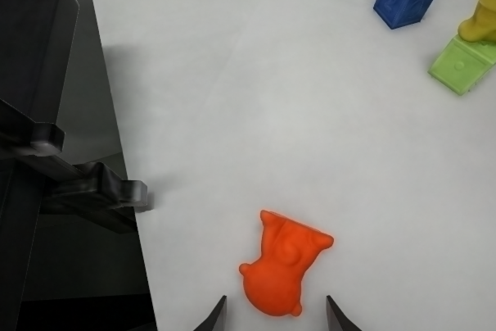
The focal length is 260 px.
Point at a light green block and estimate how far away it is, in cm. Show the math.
Location: (466, 64)
Edges: (452, 38), (486, 72)
Size in the image = √((486 - 452)² + (72 - 38)²) = 48 px
Real size ≈ 5.5 cm
Depth = focal length × real size / size in the image = 260 × 5.5 / 48 = 29.8 cm
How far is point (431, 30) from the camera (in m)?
0.39
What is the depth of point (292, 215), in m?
0.26
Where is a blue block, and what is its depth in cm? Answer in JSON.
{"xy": [410, 6], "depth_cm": 35.5}
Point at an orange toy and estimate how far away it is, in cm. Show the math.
Location: (262, 284)
Edges: (262, 312), (298, 222)
Size in the image = √((298 - 262)² + (312 - 222)²) = 97 px
Real size ≈ 7.5 cm
Depth = focal length × real size / size in the image = 260 × 7.5 / 97 = 20.1 cm
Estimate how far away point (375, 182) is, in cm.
27.8
